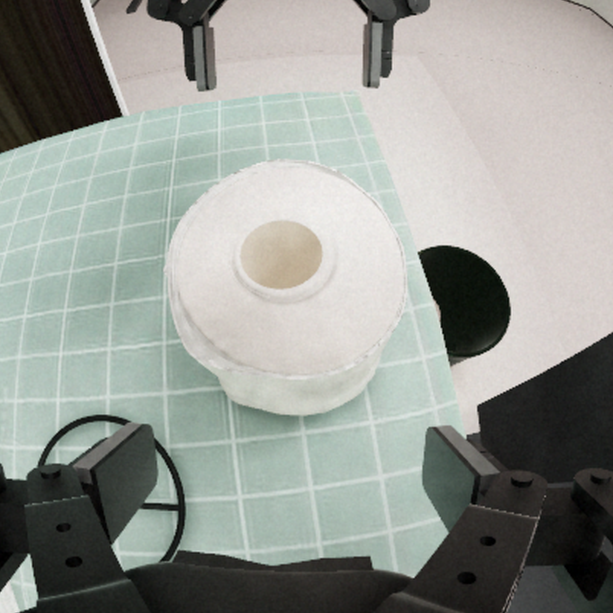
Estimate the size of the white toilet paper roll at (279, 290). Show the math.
Physical span ≈ 15.2 cm
Edge pixels: (228, 396), (338, 170)
Span in the image = √((338 - 228)² + (396 - 170)²) = 251 px
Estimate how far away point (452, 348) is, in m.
0.99
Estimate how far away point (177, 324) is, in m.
0.17
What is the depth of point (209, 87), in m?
0.18
